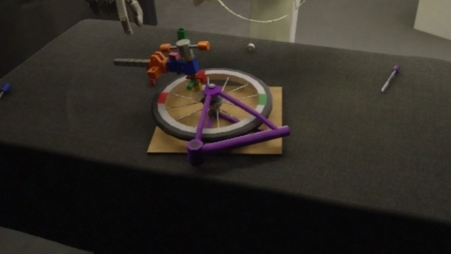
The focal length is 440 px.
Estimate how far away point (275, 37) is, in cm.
146.2
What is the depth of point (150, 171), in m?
0.907
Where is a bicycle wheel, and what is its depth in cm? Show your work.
Pixel: (200, 112)
Endpoints: (155, 122), (281, 108)
Apparent span = sqrt((281 - 155)^2 + (122 - 108)^2) = 127 px
True span ≈ 29.7 cm
Distance = focal length * true span / apparent span = 440 * 29.7 / 127 = 102.9 cm
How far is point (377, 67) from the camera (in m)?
1.248
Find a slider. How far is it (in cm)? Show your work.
Pixel: (157, 66)
Endpoints: (157, 51), (157, 78)
Apparent span = 78 - 51 = 27 px
True span ≈ 6.0 cm
Distance = focal length * true span / apparent span = 440 * 6.0 / 27 = 97.8 cm
